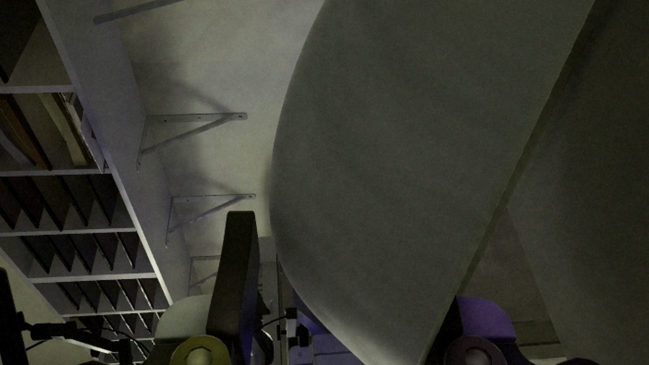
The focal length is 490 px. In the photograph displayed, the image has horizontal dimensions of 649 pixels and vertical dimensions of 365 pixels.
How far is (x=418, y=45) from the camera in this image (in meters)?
0.096

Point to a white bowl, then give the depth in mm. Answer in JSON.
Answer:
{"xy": [428, 183], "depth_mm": 94}

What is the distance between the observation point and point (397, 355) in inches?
4.46

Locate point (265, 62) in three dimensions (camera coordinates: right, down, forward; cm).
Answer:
(-15.9, -32.5, 132.8)

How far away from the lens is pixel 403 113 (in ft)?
0.316

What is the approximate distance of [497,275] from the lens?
1.185 metres

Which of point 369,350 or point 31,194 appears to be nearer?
point 369,350

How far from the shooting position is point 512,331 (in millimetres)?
107

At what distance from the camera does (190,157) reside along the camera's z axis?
5.211 feet

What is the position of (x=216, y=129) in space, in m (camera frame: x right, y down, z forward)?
(-0.331, -0.162, 1.504)

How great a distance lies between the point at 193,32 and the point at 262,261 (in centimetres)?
77.2

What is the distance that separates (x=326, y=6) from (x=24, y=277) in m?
1.684

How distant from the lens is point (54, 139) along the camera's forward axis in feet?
3.789

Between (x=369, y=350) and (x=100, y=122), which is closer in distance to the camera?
(x=369, y=350)

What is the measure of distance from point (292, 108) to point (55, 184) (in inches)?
53.79

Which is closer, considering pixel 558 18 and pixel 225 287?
pixel 558 18

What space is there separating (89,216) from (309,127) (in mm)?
1401

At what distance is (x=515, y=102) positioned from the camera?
86mm
